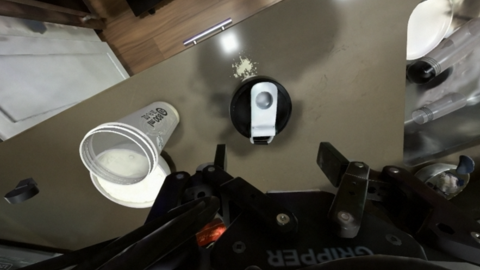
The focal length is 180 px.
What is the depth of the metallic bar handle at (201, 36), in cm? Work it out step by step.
Actual size ≈ 12.6 cm
Edge pixels: (184, 45), (231, 21)
Size in the image = √((231 - 184)² + (45 - 21)²) = 53 px
Depth = focal length × actual size / size in the image = 180 × 12.6 / 53 = 42.8 cm
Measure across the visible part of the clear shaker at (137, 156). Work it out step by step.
Actual size ≈ 9.5 cm
Edge pixels: (122, 118), (147, 178)
Size in the image = √((147 - 122)² + (178 - 118)²) = 65 px
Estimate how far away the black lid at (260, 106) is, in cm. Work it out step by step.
Actual size ≈ 9.2 cm
Edge pixels: (237, 130), (282, 85)
Size in the image = √((282 - 237)² + (130 - 85)²) = 64 px
Depth = focal length × actual size / size in the image = 180 × 9.2 / 64 = 25.9 cm
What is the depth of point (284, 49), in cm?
35.6
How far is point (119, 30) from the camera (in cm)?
108.2
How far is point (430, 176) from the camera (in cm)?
47.2
